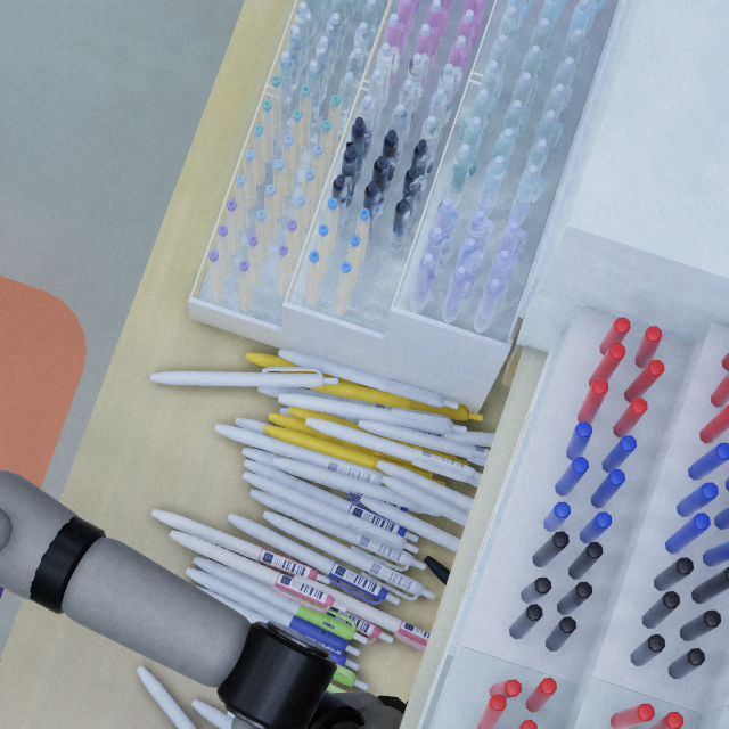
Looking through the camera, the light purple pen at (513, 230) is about 1.69 m away.
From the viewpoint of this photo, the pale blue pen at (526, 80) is 1.70 m away.
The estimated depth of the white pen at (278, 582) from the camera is 1.95 m.
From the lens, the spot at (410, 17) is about 1.85 m away.
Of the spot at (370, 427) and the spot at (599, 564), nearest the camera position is the spot at (599, 564).
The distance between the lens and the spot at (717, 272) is 1.39 m.
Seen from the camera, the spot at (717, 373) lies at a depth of 1.47 m.
